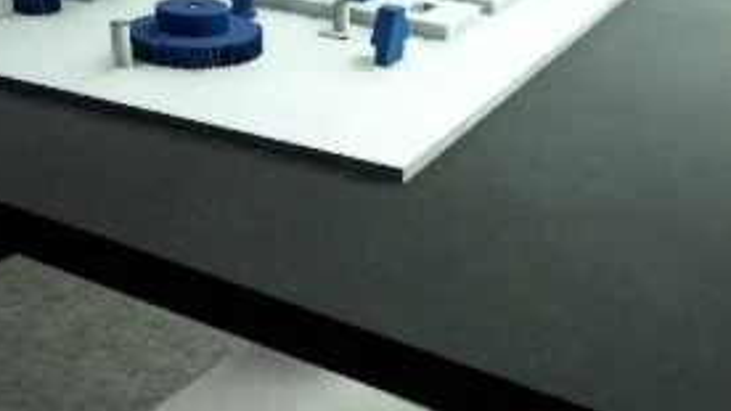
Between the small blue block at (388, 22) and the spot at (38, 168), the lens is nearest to the spot at (38, 168).
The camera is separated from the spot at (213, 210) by 322 millimetres.
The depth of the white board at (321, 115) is 389 millimetres.
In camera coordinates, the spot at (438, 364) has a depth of 258 millimetres.
